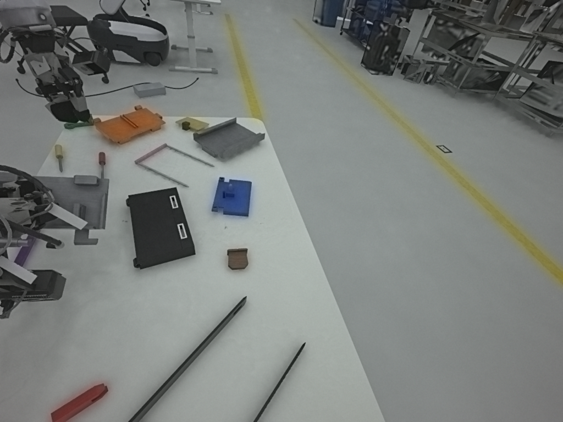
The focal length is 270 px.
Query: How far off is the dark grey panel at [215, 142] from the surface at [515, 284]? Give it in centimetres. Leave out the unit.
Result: 171.2
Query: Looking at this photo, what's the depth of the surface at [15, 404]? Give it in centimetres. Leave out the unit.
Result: 34.1
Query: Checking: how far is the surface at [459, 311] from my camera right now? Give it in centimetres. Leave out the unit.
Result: 128.8
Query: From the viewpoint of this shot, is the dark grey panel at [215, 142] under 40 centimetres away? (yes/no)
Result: no
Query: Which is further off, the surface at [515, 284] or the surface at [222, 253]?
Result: surface at [515, 284]
